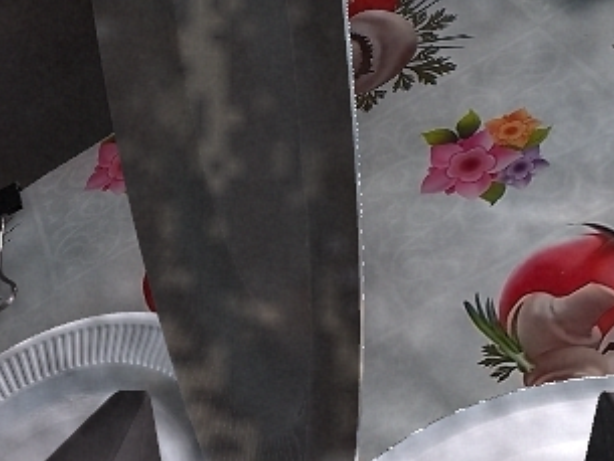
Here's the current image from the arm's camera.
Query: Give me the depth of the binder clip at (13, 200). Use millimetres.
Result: 536 millimetres
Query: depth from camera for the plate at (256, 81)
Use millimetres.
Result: 156 millimetres
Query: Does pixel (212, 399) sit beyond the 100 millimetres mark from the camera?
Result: Yes
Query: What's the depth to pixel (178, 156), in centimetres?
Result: 23.2 centimetres
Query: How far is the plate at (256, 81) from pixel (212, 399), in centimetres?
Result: 7.6 centimetres
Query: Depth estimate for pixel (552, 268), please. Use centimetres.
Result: 37.3 centimetres
